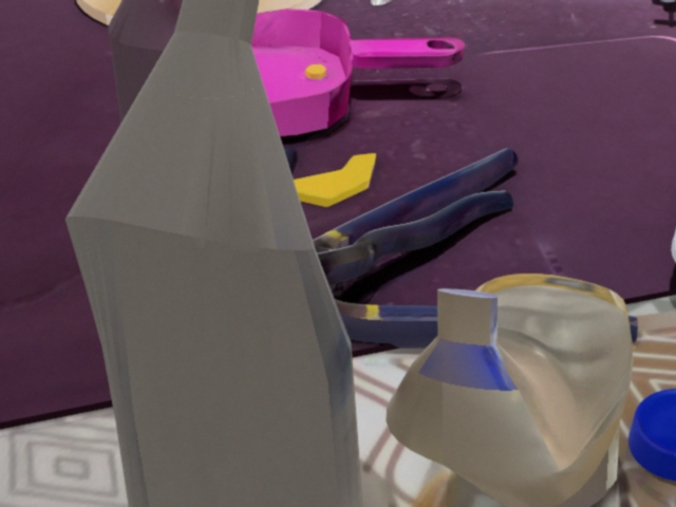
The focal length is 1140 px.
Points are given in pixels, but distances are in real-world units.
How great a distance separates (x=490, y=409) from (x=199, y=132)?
0.12 meters

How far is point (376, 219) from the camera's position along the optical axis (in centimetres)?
60.4

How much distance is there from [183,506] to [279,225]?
102 mm

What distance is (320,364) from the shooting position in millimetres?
351

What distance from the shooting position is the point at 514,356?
38.9 cm

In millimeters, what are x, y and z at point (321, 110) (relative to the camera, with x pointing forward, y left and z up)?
(694, 10, 87)

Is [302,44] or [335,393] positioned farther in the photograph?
[302,44]

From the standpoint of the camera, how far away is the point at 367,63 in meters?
0.72

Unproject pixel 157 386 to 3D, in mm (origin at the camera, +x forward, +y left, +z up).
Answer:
(340, 54, -40)

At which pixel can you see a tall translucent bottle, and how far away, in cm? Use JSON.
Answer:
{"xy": [214, 292], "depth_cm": 32.4}

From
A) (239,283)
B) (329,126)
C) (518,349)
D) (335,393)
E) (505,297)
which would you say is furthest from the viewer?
(329,126)

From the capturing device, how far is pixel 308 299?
33.6 cm

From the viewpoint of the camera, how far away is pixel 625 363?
1.334 feet

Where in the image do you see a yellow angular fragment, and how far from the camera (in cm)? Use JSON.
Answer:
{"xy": [350, 182], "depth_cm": 64.6}

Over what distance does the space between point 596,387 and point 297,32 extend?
458mm

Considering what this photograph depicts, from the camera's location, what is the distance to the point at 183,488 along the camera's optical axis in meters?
0.35

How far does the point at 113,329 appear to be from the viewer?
13.81 inches

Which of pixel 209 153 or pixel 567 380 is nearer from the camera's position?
pixel 209 153

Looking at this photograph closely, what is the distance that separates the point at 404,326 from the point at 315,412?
7.16 inches
